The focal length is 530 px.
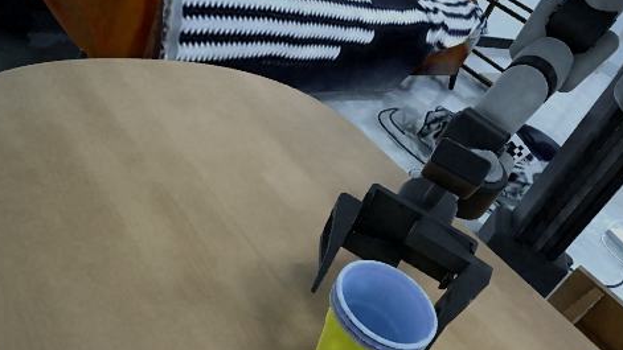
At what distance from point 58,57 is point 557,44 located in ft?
4.21

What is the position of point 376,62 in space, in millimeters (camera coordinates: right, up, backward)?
(228, 396, -1872)

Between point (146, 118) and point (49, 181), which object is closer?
point (49, 181)

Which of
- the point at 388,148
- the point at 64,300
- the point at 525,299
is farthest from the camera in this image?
the point at 388,148

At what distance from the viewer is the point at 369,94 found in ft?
6.88

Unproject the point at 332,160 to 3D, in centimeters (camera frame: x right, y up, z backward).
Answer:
(2.6, 1.8, -66.5)

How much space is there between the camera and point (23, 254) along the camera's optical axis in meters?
0.39

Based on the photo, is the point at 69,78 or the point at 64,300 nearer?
the point at 64,300

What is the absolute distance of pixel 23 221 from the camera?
0.41 metres

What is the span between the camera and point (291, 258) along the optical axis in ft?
1.62

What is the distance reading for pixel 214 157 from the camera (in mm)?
574

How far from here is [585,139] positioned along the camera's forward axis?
924 mm

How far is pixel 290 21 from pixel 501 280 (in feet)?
3.55

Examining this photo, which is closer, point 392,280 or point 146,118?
point 392,280

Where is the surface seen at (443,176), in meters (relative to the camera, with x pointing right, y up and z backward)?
(0.100, -0.001, -0.399)

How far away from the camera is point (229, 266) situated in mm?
457

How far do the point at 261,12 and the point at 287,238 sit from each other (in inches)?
40.29

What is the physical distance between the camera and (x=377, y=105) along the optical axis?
80.48 inches

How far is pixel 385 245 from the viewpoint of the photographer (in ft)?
1.55

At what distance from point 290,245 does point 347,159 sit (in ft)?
0.67

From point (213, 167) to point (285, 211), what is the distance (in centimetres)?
9.0

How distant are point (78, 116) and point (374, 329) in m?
0.36

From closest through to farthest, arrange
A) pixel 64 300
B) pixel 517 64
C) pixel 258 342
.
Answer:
pixel 64 300
pixel 258 342
pixel 517 64
